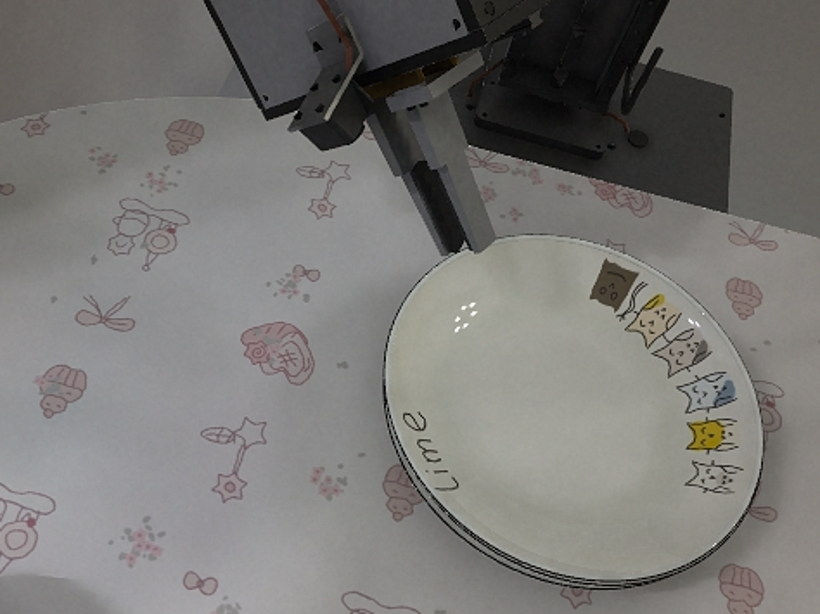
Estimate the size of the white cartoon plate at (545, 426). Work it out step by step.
True span ~ 20.3 cm
Edge pixels: (433, 268), (714, 548)
Span in the image = sqrt((714 - 433)**2 + (548 - 268)**2) = 397 px
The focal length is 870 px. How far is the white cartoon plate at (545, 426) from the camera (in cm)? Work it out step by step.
Depth = focal length * true span / span in the image = 870 * 20.3 / 397 = 44.5 cm
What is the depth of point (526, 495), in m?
0.447
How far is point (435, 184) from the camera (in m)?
0.416
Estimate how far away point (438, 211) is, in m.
0.418
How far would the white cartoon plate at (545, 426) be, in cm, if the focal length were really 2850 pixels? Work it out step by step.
Depth = focal length * true span / span in the image = 2850 * 20.3 / 397 = 145.7 cm
